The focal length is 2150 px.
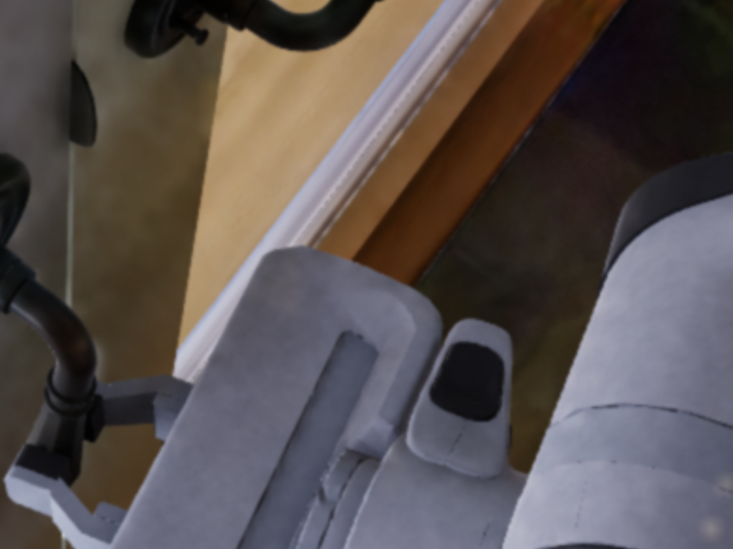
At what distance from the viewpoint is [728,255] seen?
625mm

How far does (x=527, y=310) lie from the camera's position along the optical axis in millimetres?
1723

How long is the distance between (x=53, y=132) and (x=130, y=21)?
45 millimetres

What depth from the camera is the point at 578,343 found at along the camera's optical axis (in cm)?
171.8

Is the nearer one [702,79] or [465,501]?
[465,501]

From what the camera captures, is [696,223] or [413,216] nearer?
[696,223]

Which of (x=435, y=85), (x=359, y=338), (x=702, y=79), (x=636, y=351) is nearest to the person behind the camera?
(x=636, y=351)

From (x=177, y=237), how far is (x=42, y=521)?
8.77 inches

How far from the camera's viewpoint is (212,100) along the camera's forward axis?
89.2 centimetres

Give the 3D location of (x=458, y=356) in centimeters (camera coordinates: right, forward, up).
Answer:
(3.1, 72.9, -2.8)

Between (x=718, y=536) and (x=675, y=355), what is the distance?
5.8 centimetres

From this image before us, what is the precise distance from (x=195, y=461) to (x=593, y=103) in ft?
3.70

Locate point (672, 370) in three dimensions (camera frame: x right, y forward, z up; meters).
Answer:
(0.086, 0.608, -0.027)

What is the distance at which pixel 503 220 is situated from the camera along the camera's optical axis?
1749 mm

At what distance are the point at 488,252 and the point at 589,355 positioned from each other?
3.615ft

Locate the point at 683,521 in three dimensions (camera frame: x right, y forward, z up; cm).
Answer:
(8.4, 57.9, -6.6)

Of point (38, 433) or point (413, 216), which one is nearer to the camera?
point (38, 433)

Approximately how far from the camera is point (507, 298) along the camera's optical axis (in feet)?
5.66

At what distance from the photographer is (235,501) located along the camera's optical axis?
2.328 feet

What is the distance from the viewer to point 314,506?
696 mm

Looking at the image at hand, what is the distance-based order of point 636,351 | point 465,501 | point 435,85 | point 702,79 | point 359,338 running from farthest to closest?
point 702,79
point 435,85
point 359,338
point 465,501
point 636,351

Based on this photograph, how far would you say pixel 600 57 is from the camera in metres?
1.82

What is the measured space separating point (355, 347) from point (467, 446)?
68 mm
